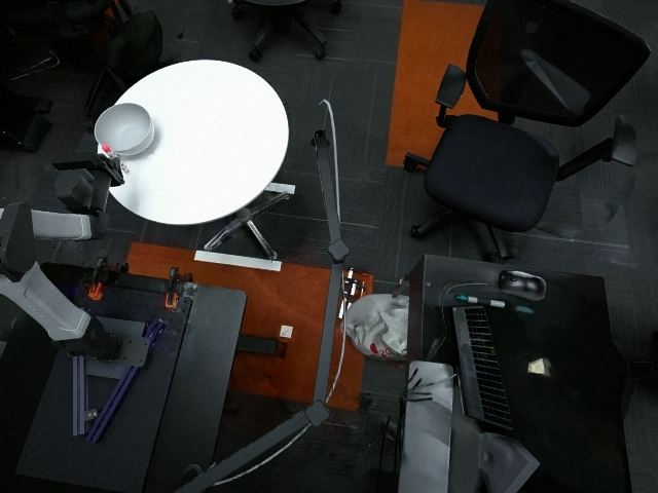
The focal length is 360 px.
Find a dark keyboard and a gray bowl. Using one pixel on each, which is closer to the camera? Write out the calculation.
Dark keyboard: pixel (475, 351), depth: about 88.6 cm
Gray bowl: pixel (112, 126), depth: about 114.0 cm
Comparison: 88.6 < 114.0
Closer to the camera: dark keyboard
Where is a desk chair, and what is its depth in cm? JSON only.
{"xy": [134, 41], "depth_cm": 180.9}
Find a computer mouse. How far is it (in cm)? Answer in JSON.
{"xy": [531, 286], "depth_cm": 92.3}
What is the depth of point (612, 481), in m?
0.825
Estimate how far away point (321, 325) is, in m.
1.678
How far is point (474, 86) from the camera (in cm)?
136.3
